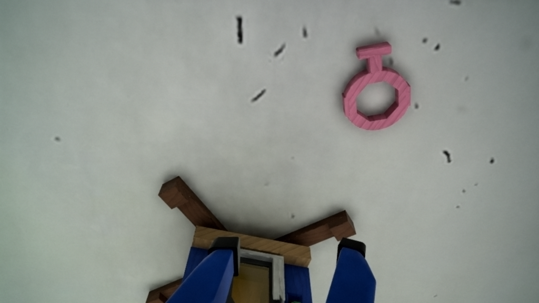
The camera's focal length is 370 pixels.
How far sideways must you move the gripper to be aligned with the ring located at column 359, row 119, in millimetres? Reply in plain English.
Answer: The TCP must translate sideways to align with the ring located at column 359, row 119, by 51 mm to the right.
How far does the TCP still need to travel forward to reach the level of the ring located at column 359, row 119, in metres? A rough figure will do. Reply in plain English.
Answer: Depth-wise, along the approach, the ring located at column 359, row 119 lies in front of the fingers by 0.06 m.
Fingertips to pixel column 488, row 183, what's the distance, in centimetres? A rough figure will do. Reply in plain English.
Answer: Pixel column 488, row 183 sits 16 cm from the gripper's fingertips.
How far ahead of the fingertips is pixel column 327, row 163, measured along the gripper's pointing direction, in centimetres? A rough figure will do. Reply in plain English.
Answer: The forward distance from the fingertips along the tool axis to pixel column 327, row 163 is 7 cm.
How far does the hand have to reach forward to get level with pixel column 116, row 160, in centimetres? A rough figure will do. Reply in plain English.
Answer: Moving straight along its axis, the tool tip reaches the level of pixel column 116, row 160 after 7 cm.
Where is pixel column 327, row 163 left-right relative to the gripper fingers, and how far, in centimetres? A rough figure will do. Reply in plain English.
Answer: To line the gripper up with pixel column 327, row 163, it needs to move 4 cm to the right.
